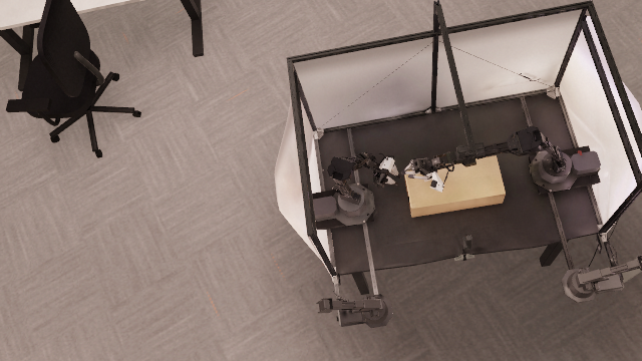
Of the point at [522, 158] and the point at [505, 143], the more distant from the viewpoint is the point at [522, 158].
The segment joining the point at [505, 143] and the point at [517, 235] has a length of 0.5 m.
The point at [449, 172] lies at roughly 2.8 m from the camera.
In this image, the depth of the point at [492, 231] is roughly 2.8 m.
